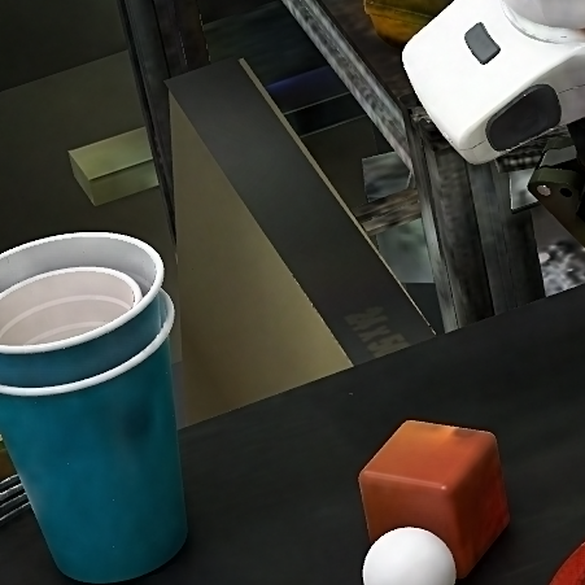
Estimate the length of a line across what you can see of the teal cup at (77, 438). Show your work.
Actual size ≈ 7.6 cm
Opposite edges: (5, 443), (177, 433)
Apparent size = √((177 − 5)² + (443 − 433)²) = 172 px
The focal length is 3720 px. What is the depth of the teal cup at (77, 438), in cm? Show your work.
Distance from the camera = focal length × actual size / apparent size = 3720 × 7.6 / 172 = 164.4 cm
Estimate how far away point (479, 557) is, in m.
1.625
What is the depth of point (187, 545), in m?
1.680
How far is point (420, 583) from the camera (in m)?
1.578
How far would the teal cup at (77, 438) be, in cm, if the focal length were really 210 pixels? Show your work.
Distance from the camera = focal length × actual size / apparent size = 210 × 7.6 / 172 = 9.3 cm
